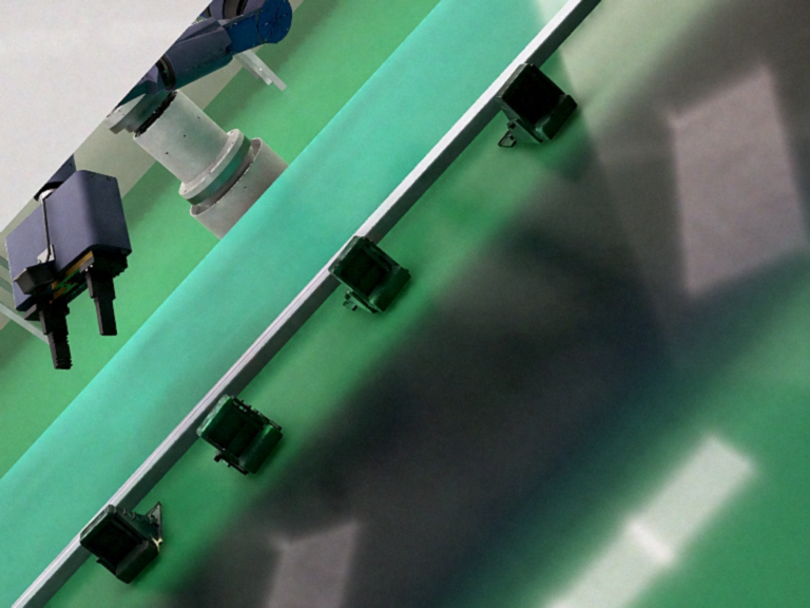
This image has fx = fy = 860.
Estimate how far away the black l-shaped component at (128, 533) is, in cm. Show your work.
Actual size ≈ 7.8 cm
Endpoints: (99, 563), (160, 502)
Size in pixels = √((160 − 99)² + (563 − 502)²) = 86 px
Distance = focal length × actual size ÷ size in pixels = 860 × 7.8 ÷ 86 = 78.0 cm
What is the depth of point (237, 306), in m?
1.023
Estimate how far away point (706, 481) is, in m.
0.422
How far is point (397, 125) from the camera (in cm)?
104.0
